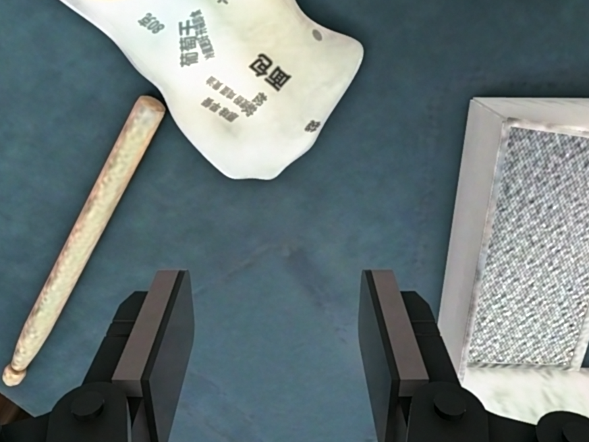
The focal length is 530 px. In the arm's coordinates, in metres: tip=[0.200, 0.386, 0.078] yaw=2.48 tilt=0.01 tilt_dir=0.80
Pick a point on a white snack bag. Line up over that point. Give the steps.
White snack bag: at (253, 80)
Where the gripper would land: (283, 110)
Error right in the picture ≈ -0.014 m
Error up in the picture ≈ 0.015 m
Picture right, in the arm's axes = (cos(yaw), sin(yaw)) = (cos(2.48), sin(2.48)) = (-0.789, 0.614)
Picture up, in the arm's axes = (-sin(yaw), cos(yaw)) = (-0.614, -0.789)
Move = error right × picture right + error up × picture up = -0.014 × (-0.789, 0.614) + 0.015 × (-0.614, -0.789) = (0.002, -0.020) m
Target = tip + move = (0.200, 0.386) + (0.002, -0.020) = (0.202, 0.366) m
Length of the move = √(0.002² + (-0.020)²) = 0.02010 m
Lined up before the move (within 0.02 m)? 0.02010 ≥ 0.02, so no
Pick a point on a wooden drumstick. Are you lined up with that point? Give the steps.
Wooden drumstick: at (140, 116)
Where the gripper would land: (283, 110)
Error right in the picture ≈ -0.073 m
Error up in the picture ≈ -0.007 m
Picture right, in the arm's axes = (cos(yaw), sin(yaw)) = (cos(2.48), sin(2.48)) = (-0.789, 0.614)
Picture up, in the arm's axes = (-sin(yaw), cos(yaw)) = (-0.614, -0.789)
Move = error right × picture right + error up × picture up = -0.073 × (-0.789, 0.614) + (-0.007) × (-0.614, -0.789) = (0.062, -0.039) m
Target = tip + move = (0.200, 0.386) + (0.062, -0.039) = (0.262, 0.347) m
Length of the move = √(0.062² + (-0.039)²) = 0.073 m
Lined up (within 0.02 m)? 0.073 ≥ 0.02, so no
